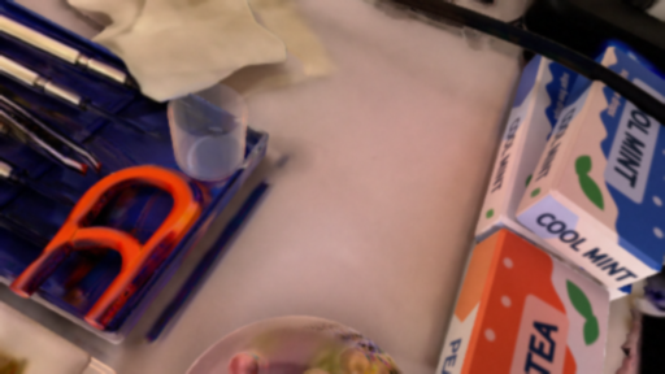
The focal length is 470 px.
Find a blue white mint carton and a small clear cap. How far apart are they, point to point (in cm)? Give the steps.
Blue white mint carton: pixel (618, 143), depth ≈ 13.8 cm
Small clear cap: pixel (212, 156), depth ≈ 12.2 cm
Offset in the image plane ≈ 11.5 cm
Depth offset = 13.8 − 12.2 = 1.6 cm
Total distance = √(offset in the image plane² + depth offset²) = √(11.5² + 1.6²) = 11.6 cm
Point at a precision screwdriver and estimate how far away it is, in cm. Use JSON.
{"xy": [20, 31], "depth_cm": 13.9}
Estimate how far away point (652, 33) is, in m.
0.175
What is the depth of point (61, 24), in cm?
15.7
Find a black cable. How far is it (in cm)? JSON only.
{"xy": [459, 12], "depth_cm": 16.2}
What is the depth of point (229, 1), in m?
0.169
